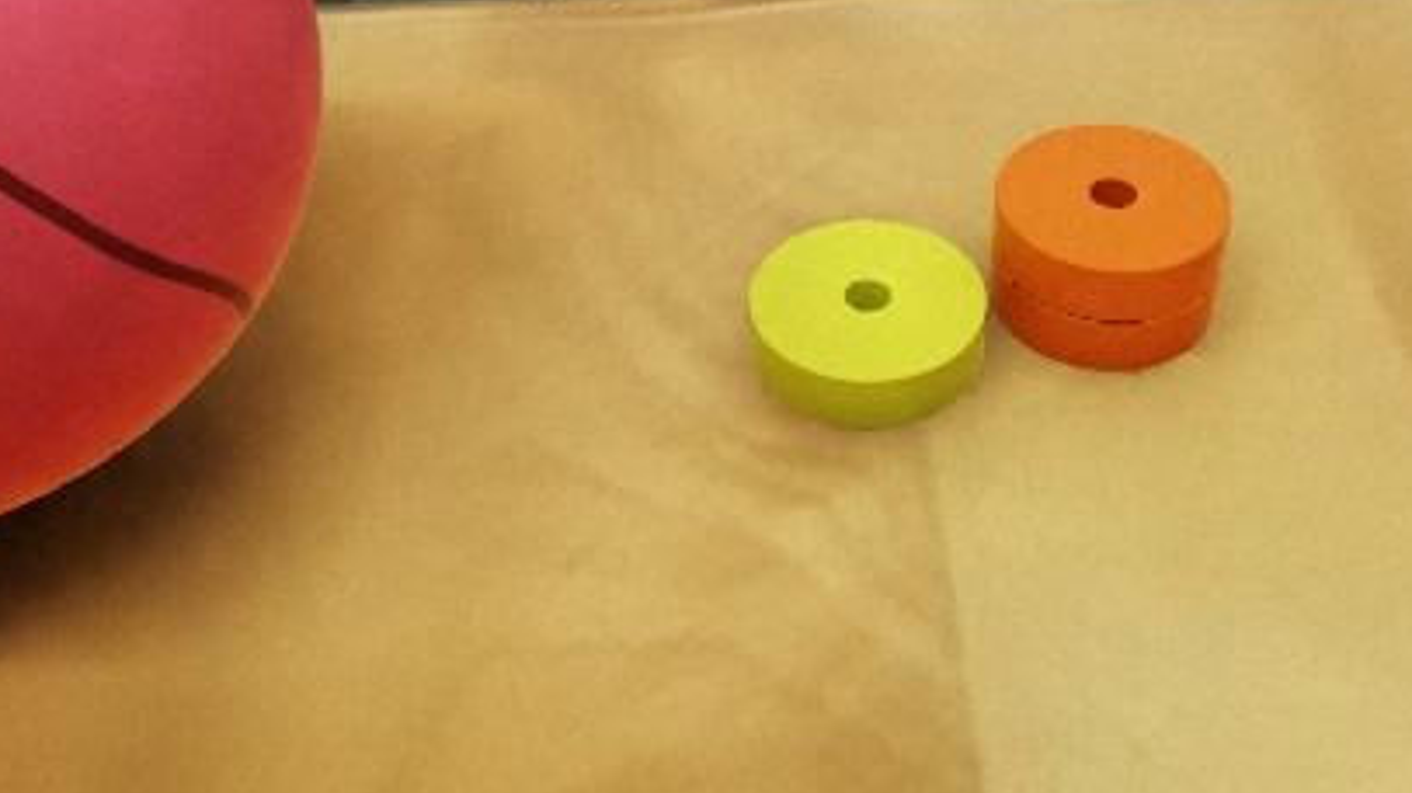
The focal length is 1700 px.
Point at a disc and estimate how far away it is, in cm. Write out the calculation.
Position in the image: (1069, 241)
Edges: (991, 222), (1231, 222)
Span in pixels = 1231 - 991 = 240 px
True span: about 3.6 cm
Distance from the camera = focal length * true span / span in pixels = 1700 * 3.6 / 240 = 25.5 cm
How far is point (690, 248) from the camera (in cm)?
28.3
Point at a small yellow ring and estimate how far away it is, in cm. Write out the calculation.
Position in the image: (850, 311)
Edges: (752, 323), (983, 323)
Span in pixels = 983 - 752 = 231 px
True span: about 3.4 cm
Distance from the camera = focal length * true span / span in pixels = 1700 * 3.4 / 231 = 25.0 cm
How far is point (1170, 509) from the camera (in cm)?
23.9
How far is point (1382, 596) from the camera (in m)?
0.227
